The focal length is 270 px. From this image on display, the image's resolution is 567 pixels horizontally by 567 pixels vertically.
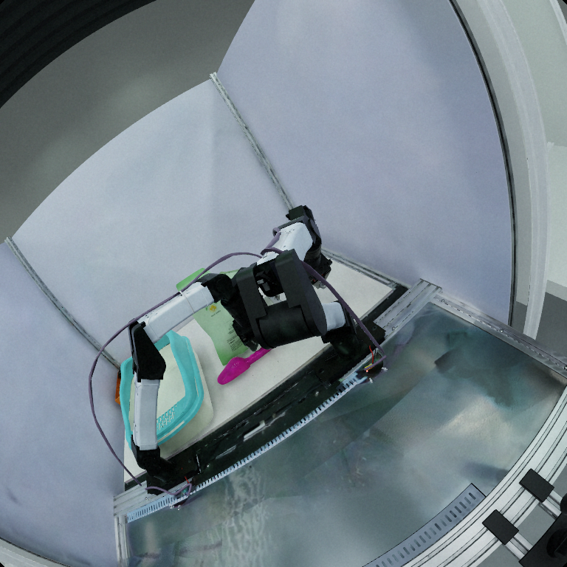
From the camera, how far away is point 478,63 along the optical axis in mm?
233

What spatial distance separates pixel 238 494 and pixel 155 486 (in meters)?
0.264

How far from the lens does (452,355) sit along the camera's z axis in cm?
51.5

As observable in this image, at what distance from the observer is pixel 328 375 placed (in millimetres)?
633

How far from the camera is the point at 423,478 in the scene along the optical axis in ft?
1.171

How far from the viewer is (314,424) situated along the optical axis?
1.863 ft

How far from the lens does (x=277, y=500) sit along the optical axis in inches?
17.69

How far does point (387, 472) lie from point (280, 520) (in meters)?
0.234

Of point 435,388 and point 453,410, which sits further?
point 435,388

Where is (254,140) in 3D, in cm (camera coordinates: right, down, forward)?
(-13.2, -64.7, 112.3)

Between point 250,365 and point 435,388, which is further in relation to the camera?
point 250,365

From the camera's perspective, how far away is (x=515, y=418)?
33.1 centimetres

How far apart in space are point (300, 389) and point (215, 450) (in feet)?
0.948

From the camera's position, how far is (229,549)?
0.379 meters

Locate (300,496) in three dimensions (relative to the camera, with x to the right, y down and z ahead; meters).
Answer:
(0.034, 0.432, 0.439)

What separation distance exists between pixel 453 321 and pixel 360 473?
412mm

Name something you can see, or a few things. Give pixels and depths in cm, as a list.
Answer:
- magenta scoop [230,371]: 81.7 cm
